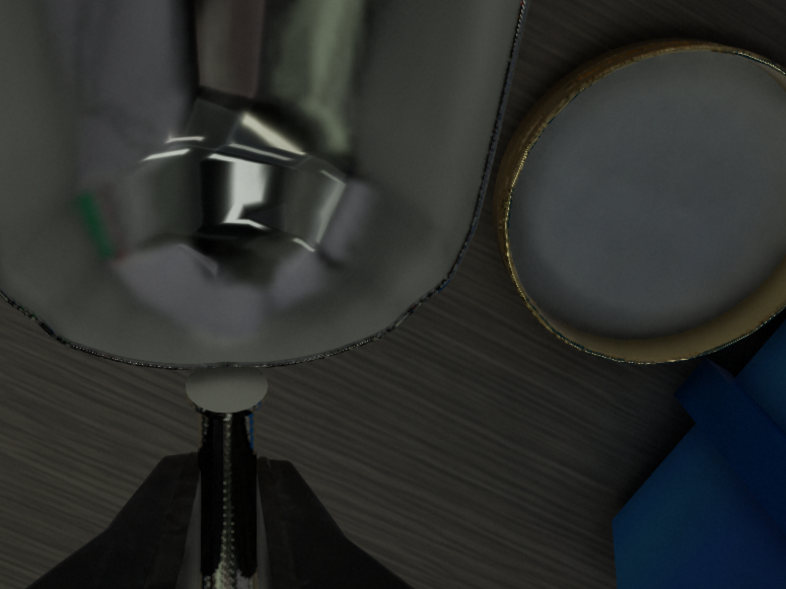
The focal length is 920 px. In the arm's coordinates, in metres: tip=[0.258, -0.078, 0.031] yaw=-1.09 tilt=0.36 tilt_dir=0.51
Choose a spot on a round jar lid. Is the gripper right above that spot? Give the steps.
Round jar lid: at (679, 235)
Going straight down, the gripper lands at: (239, 207)
Offset right in the image ≈ 0.118 m
Offset up in the image ≈ -0.006 m
Image right, in the arm's axes = (cos(yaw), sin(yaw)) = (cos(-1.09), sin(-1.09)) = (0.462, -0.887)
Image up, in the arm's axes = (-sin(yaw), cos(yaw)) = (0.887, 0.462)
Move = offset right * image right + offset up * image up = 0.118 * (0.462, -0.887) + (-0.006) * (0.887, 0.462) = (0.049, -0.107) m
Target = tip + move = (0.258, -0.078) + (0.049, -0.107) = (0.307, -0.185) m
Length of the move = sqrt(0.049^2 + (-0.107)^2) = 0.118 m
Lined up (within 0.02 m)? 0.118 >= 0.02, so no
